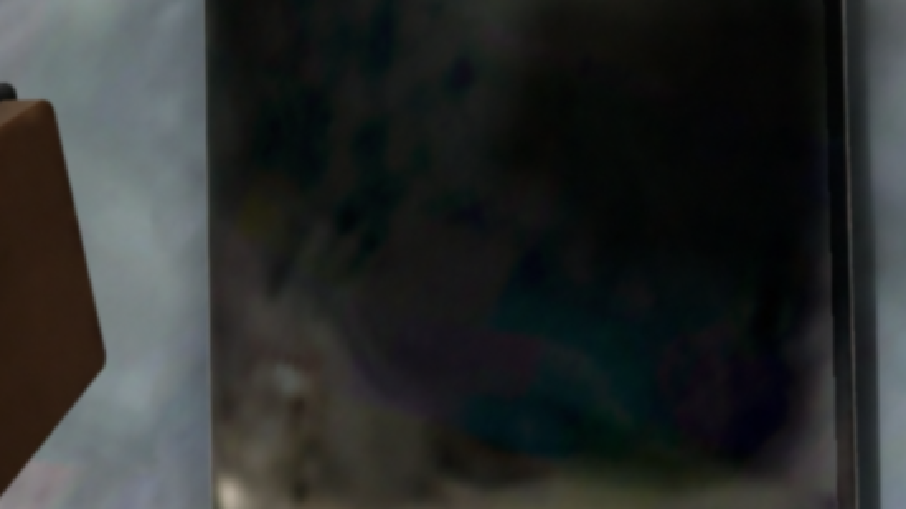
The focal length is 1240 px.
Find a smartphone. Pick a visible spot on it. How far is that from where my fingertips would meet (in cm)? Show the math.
Where the fingertips would meet: at (622, 161), depth ~ 9.9 cm
Smartphone: at (586, 250), depth ~ 14.6 cm
Ahead = object depth - fingertip depth = 14.6 - 9.9 = 4.7 cm
Right of the fingertips ~ -0.3 cm
Down from the fingertips ~ 0.5 cm
Total distance = sqrt(ahead**2 + right**2 + down**2) = sqrt(4.7**2 + (-0.3)**2 + 0.5**2) = 4.7 cm
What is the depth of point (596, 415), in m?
0.146
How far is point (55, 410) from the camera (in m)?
0.082
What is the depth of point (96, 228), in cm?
15.7
